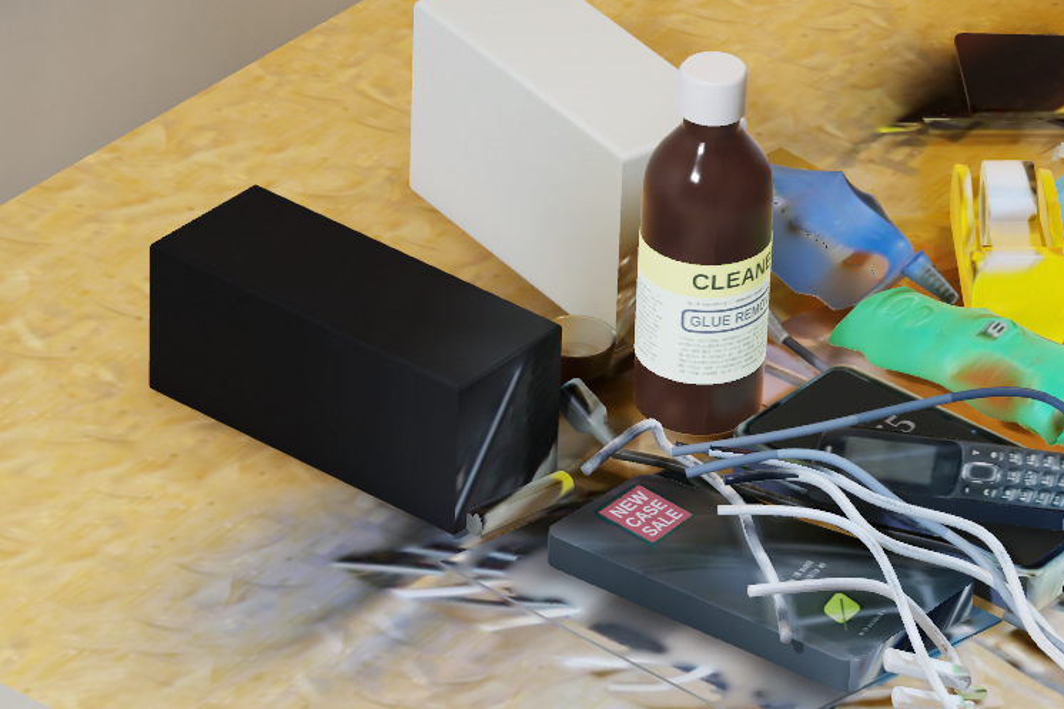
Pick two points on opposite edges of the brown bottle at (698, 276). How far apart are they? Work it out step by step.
True span ≈ 5.6 cm
Edges: (637, 274), (770, 280)
Span in the image = sqrt((770 - 637)^2 + (280 - 274)^2) = 133 px
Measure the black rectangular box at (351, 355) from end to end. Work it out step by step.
True span ≈ 19.1 cm
Edges: (149, 259), (557, 454)
Span in the image = sqrt((557 - 149)^2 + (454 - 259)^2) = 452 px
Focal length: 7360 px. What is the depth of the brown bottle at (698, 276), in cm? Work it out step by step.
Distance from the camera = focal length * true span / span in the image = 7360 * 5.6 / 133 = 309.9 cm
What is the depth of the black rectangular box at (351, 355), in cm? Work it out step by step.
Distance from the camera = focal length * true span / span in the image = 7360 * 19.1 / 452 = 311.0 cm
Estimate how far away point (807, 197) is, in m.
3.192
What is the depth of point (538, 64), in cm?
319.8
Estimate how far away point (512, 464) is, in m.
3.072
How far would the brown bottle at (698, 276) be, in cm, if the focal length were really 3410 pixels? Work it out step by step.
Distance from the camera = focal length * true span / span in the image = 3410 * 5.6 / 133 = 143.6 cm
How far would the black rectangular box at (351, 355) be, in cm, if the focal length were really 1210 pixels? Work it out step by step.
Distance from the camera = focal length * true span / span in the image = 1210 * 19.1 / 452 = 51.1 cm
